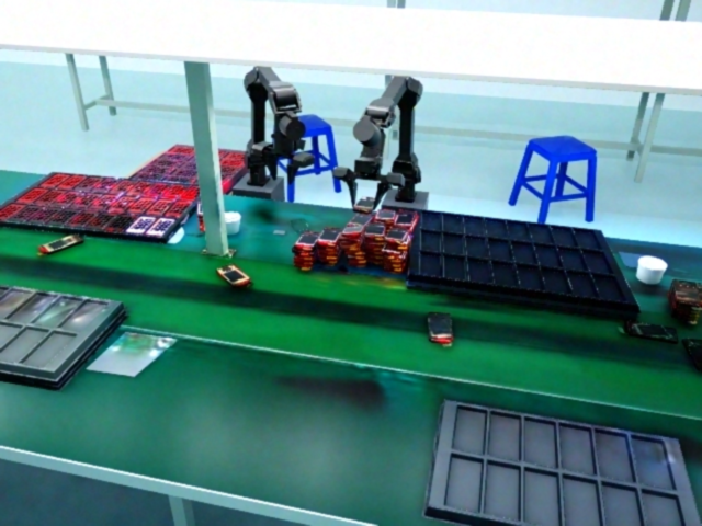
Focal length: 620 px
Given the white post at <213, 231> and the spot at <248, 163>, return the one closer to the camera.
white post at <213, 231>
Would the black trays at <42, 347> be more than 0.9 metres from the camera in this shot? (yes/no)
Yes.
What is the range offset of the black empty tray at <524, 246> behind the black phone at <645, 330> in m?
0.29
Report the depth value at the spot at <81, 306>. (Unit: m)
1.45
Give the depth of the spot at <561, 265> relative to the camera. (Unit: m)
1.63
Roughly how far is the black trays at <42, 347> from the flat rectangular sheet at <148, 347> in the actual scene in m?
0.22
I want to know how far the spot at <53, 14> is from the camera. (Unit: m)
1.30
what is distance of the flat rectangular sheet at <148, 347> to the camera
(Unit: m)
1.38
